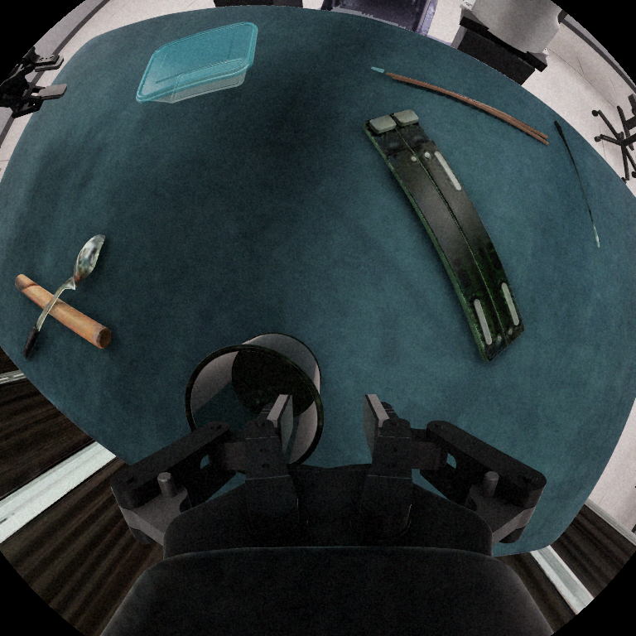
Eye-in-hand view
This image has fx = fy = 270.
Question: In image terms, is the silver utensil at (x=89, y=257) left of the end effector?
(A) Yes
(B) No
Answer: A

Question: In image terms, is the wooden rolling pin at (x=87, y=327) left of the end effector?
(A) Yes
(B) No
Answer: A

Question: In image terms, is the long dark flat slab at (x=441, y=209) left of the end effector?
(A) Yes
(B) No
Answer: B

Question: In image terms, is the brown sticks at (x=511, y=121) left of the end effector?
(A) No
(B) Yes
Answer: A

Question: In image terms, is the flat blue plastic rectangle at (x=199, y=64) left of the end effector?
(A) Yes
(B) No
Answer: A

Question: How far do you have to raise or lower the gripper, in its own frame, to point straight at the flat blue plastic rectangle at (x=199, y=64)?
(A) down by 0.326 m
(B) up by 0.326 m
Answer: B

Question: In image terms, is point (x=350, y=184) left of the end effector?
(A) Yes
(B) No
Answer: B

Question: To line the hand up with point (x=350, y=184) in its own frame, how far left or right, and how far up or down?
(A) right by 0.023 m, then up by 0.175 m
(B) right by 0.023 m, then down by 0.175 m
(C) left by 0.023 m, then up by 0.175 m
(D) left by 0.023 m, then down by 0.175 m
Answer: A

